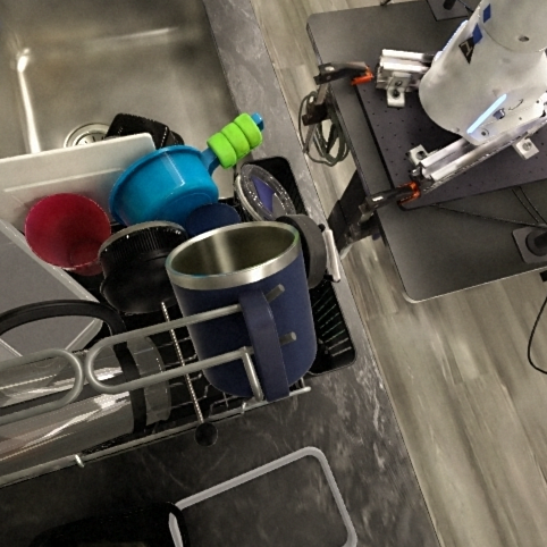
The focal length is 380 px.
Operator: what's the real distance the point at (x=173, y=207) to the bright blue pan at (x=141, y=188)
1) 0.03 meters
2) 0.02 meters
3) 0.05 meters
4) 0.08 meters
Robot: 1
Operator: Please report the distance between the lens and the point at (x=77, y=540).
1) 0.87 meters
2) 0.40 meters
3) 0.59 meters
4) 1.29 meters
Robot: 2
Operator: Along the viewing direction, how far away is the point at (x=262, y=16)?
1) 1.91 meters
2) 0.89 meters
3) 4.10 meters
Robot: 1
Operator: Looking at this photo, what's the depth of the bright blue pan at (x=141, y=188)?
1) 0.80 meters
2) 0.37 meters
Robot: 2
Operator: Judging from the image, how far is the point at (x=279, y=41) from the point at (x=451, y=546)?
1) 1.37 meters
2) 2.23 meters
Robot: 2
